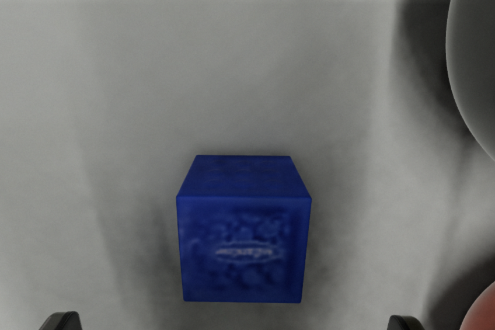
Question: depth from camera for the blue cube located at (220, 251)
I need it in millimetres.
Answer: 126 millimetres from the camera.

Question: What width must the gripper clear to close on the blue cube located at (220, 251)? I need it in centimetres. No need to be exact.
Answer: Somewhere near 5 centimetres.

